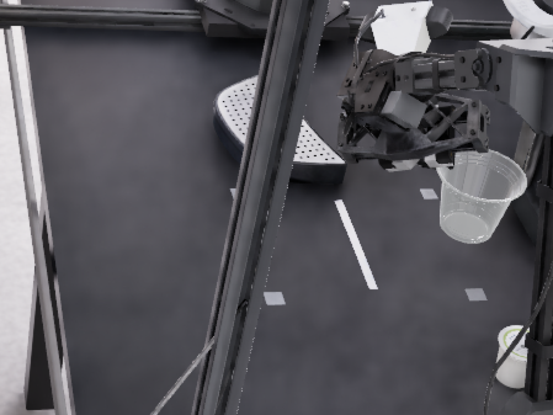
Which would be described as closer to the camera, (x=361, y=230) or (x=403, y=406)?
(x=403, y=406)

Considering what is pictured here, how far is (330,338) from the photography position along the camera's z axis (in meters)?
1.41

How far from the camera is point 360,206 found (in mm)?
1591

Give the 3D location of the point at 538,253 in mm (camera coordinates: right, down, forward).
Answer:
(188, 33, 1044)

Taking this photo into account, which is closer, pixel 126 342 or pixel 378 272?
pixel 126 342

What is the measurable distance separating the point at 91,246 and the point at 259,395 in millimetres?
251

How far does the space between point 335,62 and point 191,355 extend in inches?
23.06

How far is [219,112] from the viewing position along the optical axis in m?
1.63

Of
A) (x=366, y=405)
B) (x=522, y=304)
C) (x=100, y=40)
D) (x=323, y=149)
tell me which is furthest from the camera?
(x=100, y=40)

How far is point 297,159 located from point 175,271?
0.22 metres

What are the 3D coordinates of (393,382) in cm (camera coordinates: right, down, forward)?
(11.1, 16.6, 137.6)

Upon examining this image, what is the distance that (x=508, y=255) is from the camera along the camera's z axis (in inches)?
61.62

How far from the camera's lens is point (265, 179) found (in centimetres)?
70.1

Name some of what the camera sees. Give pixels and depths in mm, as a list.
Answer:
- perforated drip tray [326, 174]: 1598 mm
- clear plastic cup [467, 211]: 1494 mm

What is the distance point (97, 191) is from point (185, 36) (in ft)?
1.15

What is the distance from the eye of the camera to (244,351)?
29.95 inches

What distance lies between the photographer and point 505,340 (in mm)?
1385

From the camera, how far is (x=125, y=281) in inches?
56.13
